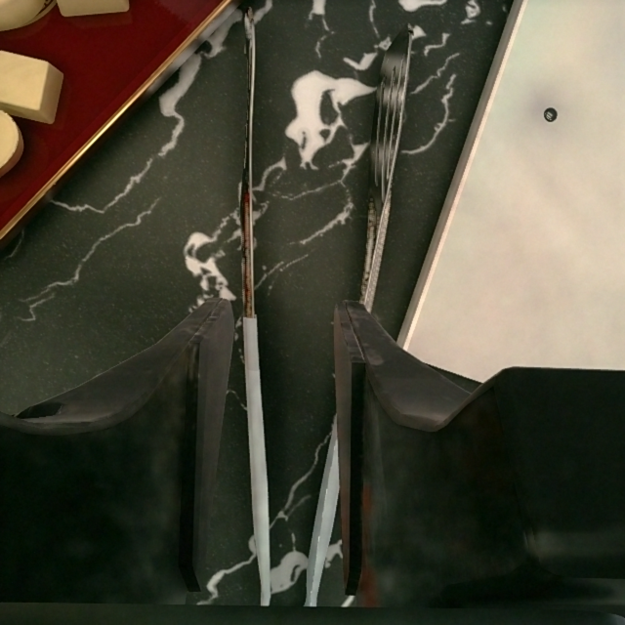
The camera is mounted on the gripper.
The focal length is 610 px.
camera distance: the spot at (250, 169) less than the spot at (219, 179)?
Answer:
yes
camera distance: the spot at (29, 519) less than the spot at (272, 515)?
Answer:
yes
I want to know how far the spot at (511, 236) is from the camera.
Answer:
The camera is 0.243 m from the spot at (511, 236).
Give me the range from the camera to the spot at (152, 16).
Answer:
I'd say 0.244 m.
What's the distance to the spot at (267, 307) from the camera position?
Answer:
It's roughly 0.254 m from the lens.
